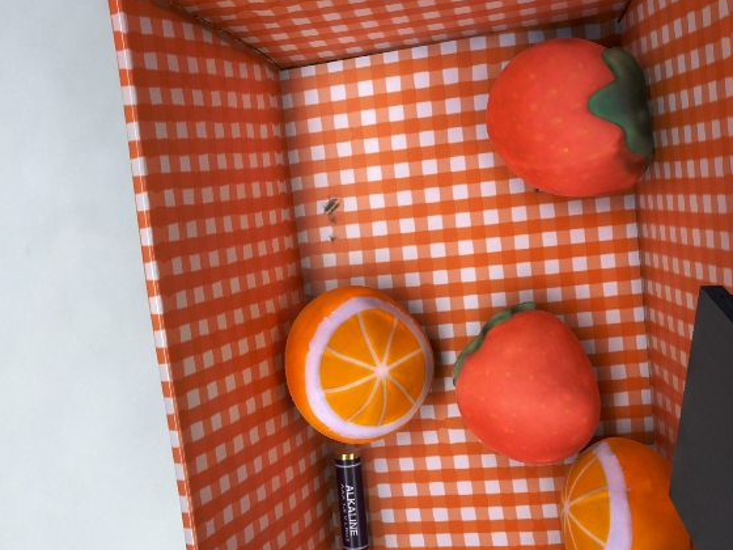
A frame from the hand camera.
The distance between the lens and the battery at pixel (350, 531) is 37 cm.
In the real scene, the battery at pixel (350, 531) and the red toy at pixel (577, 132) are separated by 18 cm, point to point.
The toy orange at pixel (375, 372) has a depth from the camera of 33 cm.
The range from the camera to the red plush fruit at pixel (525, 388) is 32 cm.
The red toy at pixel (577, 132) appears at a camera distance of 31 cm.
